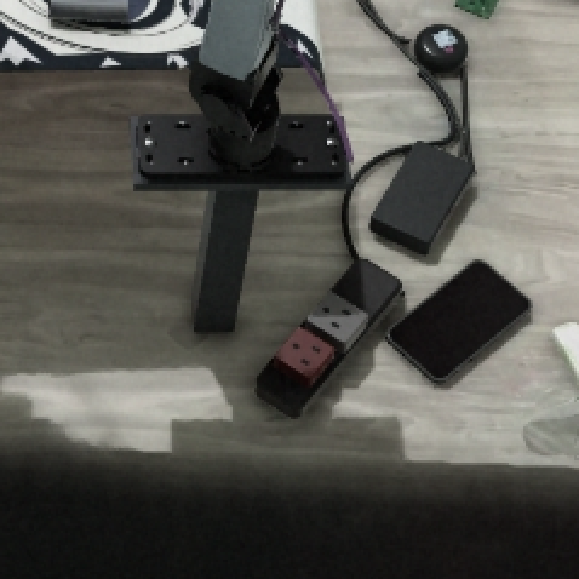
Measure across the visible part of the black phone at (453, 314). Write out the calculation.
True span ≈ 8.5 cm
Edge pixels: (434, 290), (483, 351)
Span in the image = √((483 - 434)² + (351 - 290)²) = 78 px
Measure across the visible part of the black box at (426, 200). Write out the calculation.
True span ≈ 7.4 cm
Edge pixels: (392, 180), (452, 215)
Span in the image = √((452 - 392)² + (215 - 180)²) = 69 px
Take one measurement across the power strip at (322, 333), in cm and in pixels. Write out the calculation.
True span ≈ 6.3 cm
Edge pixels: (305, 319), (351, 357)
Span in the image = √((351 - 305)² + (357 - 319)²) = 60 px
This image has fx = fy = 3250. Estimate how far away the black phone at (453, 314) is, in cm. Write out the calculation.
Depth = focal length · true span / span in the image = 3250 · 8.5 / 78 = 354.2 cm
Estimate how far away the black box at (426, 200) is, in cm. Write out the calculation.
Depth = focal length · true span / span in the image = 3250 · 7.4 / 69 = 348.6 cm
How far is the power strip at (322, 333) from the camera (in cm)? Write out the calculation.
Depth = focal length · true span / span in the image = 3250 · 6.3 / 60 = 341.2 cm
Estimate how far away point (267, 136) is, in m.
3.079
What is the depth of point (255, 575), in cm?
319.6
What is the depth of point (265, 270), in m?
3.413
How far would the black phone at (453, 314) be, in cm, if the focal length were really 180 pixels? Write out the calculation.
Depth = focal length · true span / span in the image = 180 · 8.5 / 78 = 19.6 cm
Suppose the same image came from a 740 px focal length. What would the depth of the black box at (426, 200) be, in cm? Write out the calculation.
Depth = focal length · true span / span in the image = 740 · 7.4 / 69 = 79.4 cm
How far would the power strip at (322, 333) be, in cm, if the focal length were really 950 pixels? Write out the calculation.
Depth = focal length · true span / span in the image = 950 · 6.3 / 60 = 99.8 cm
